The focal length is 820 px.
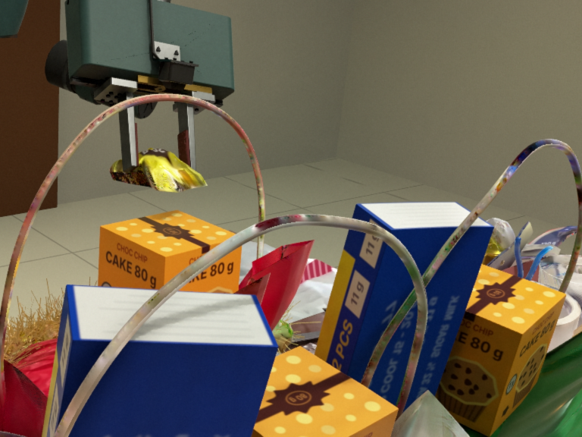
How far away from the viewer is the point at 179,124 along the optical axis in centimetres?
75.5

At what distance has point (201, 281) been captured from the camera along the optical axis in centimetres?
65.8

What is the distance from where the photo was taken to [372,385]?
610mm

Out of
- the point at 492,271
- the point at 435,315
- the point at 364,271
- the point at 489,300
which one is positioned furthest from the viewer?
the point at 492,271

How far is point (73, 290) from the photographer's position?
379 millimetres

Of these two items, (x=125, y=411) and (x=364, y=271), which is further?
(x=364, y=271)

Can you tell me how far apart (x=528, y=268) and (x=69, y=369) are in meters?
0.703

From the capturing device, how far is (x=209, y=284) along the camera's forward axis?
0.666 meters

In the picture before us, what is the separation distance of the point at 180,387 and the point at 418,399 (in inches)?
7.57

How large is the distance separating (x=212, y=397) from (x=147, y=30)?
0.429 metres

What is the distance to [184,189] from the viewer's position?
69.1 cm

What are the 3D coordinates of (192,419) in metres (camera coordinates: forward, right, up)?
(0.392, -0.047, -0.096)

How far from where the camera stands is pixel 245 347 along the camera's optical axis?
0.376 metres

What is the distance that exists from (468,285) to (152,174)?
27.5 centimetres

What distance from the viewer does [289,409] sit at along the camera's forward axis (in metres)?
0.473

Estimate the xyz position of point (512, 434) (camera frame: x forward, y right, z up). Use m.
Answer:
(0.642, 0.172, -0.167)

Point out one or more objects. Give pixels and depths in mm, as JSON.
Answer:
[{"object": "yellow wrapped sweet", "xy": [159, 173], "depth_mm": 690}, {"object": "gift container", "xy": [17, 394], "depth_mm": 562}]

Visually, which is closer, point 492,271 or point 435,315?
point 435,315
